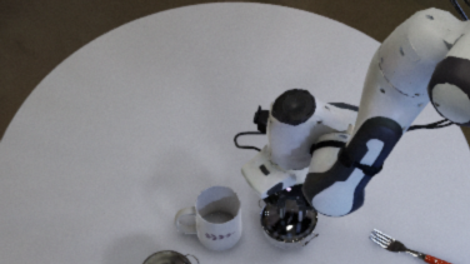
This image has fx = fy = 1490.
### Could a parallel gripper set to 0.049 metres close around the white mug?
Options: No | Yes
No

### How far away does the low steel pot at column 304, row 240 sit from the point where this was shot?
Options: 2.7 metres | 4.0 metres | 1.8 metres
2.7 metres

